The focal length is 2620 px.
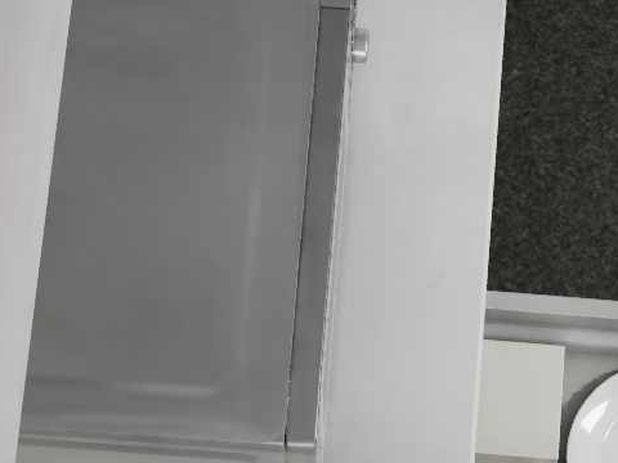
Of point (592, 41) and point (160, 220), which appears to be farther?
point (592, 41)

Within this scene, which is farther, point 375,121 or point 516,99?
point 516,99

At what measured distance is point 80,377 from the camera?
6.466ft

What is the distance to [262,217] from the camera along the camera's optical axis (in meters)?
2.013

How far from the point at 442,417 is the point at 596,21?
1.202 m

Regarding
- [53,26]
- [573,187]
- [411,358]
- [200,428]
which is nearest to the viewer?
[53,26]

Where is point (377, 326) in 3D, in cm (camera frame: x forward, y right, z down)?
(225.1, 5.9, 8.1)

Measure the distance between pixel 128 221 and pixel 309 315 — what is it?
15.8cm

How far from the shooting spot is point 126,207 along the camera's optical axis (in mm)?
2015

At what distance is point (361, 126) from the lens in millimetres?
2311

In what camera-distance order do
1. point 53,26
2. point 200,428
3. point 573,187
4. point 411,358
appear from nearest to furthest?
point 53,26
point 200,428
point 411,358
point 573,187

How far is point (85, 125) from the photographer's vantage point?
2037 mm

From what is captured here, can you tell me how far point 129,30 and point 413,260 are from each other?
36.1cm

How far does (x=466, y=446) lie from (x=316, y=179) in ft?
1.051

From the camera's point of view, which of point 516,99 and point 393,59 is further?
point 516,99

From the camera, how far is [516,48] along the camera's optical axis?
3308 millimetres

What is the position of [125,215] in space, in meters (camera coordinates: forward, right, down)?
(2.013, -0.141, -0.012)

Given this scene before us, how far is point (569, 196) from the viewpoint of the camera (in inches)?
127.65

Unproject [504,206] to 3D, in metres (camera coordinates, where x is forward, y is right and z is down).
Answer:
(3.239, 0.242, -0.031)

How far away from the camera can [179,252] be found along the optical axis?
6.570ft

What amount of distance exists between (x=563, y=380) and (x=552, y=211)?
81.8 centimetres

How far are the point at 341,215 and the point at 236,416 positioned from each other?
35.2cm

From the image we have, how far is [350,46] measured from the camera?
2178 mm
